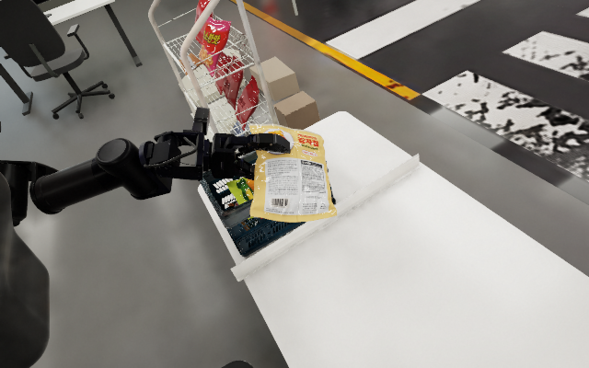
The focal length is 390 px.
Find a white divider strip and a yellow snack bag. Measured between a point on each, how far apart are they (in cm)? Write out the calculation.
White divider strip: pixel (243, 270), depth ~ 97.4 cm
Yellow snack bag: pixel (303, 185), depth ~ 78.5 cm
Gap in the image plane ~ 26.1 cm
Depth gap = 97.4 - 78.5 = 18.9 cm
Distance = sqrt(gap in the image plane**2 + depth gap**2) = sqrt(26.1**2 + 18.9**2) = 32.2 cm
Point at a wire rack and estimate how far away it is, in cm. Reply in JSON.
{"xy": [195, 31], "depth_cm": 133.3}
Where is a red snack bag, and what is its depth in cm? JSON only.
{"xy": [232, 86], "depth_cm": 178.4}
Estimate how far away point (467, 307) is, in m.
0.79
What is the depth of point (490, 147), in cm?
215.8
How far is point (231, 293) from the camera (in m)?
1.87
